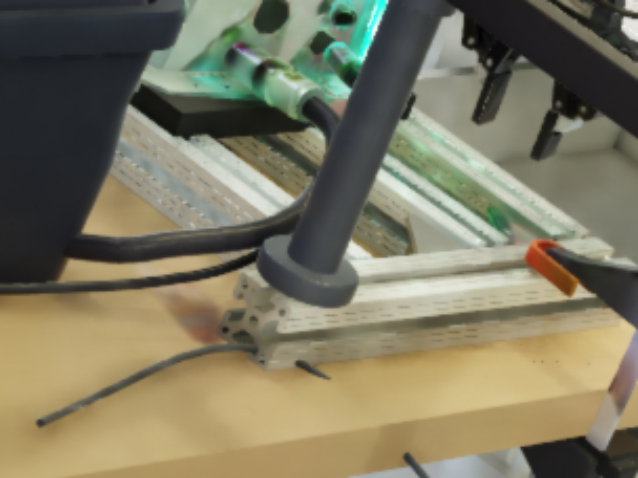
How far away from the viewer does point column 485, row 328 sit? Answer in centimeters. Somewhere near 224 cm.
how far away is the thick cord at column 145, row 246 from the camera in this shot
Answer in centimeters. That's 209 cm.
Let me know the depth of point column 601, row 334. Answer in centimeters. Approximately 232 cm.
